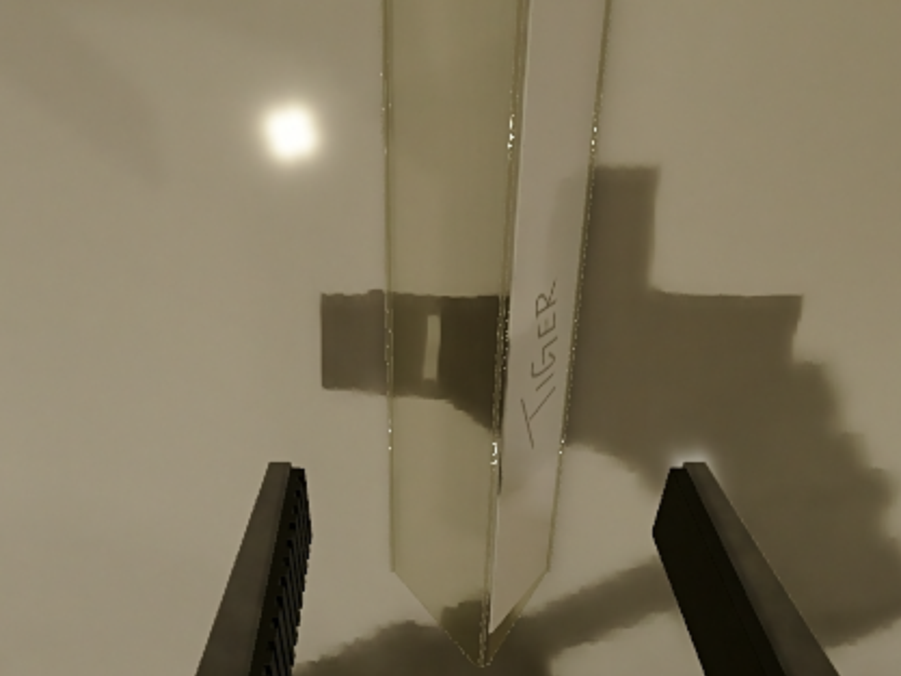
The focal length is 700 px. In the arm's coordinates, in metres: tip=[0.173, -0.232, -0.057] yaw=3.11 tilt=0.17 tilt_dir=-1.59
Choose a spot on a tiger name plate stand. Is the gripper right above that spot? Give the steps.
Tiger name plate stand: at (504, 178)
Spot straight below the gripper: (466, 385)
Error right in the picture ~ 0.006 m
Error up in the picture ~ 0.057 m
Picture right, in the arm's axes = (cos(yaw), sin(yaw)) = (cos(3.11), sin(3.11)) = (-1.000, 0.032)
Picture up, in the arm's axes = (-sin(yaw), cos(yaw)) = (-0.032, -1.000)
Move = error right * picture right + error up * picture up = 0.006 * (-1.000, 0.032) + 0.057 * (-0.032, -1.000) = (-0.008, -0.057) m
Target = tip + move = (0.173, -0.232) + (-0.008, -0.057) = (0.165, -0.289) m
Length of the move = sqrt((-0.008)**2 + (-0.057)**2) = 0.058 m
Lined up (within 0.02 m)? 0.058 >= 0.02, so no
